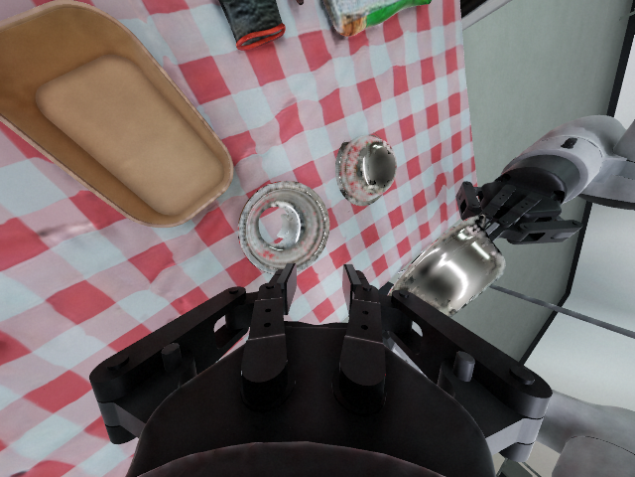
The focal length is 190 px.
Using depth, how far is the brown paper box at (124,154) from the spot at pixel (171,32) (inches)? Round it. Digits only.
5
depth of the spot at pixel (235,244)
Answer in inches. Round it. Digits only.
11
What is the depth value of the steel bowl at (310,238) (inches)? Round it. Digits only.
12
